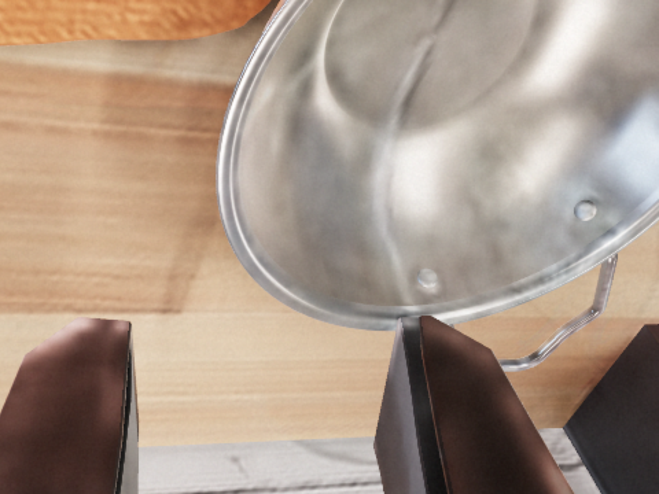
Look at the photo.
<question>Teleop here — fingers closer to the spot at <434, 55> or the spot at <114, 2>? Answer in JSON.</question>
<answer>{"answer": "spot at <114, 2>"}</answer>
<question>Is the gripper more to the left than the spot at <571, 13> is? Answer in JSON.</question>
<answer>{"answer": true}</answer>
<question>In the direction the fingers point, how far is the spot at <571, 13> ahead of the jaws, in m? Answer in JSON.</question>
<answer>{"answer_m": 0.083}</answer>
